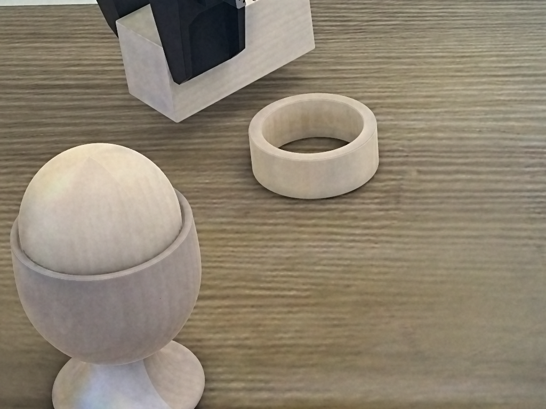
- Tell me the distance between the camera and pixel <359, 55>. In inches, please.
= 25.4
- Tell me the distance between the camera and pixel <85, 255>. In inches, please.
= 17.5
- Tell me the distance between the camera and the ring near <363, 162>. In inches, please.
= 22.4
- Tell me the distance between the camera and the wooden egg cup near <119, 307>. In inches, please.
= 17.7
- Tell me the distance between the camera and pixel <10, 279>. In inches, please.
= 21.6
- Tell me the distance between the camera and pixel <238, 6>. In inches, please.
= 21.4
- Pixel <482, 384> is how far from the camera? In inches, please.
= 19.3
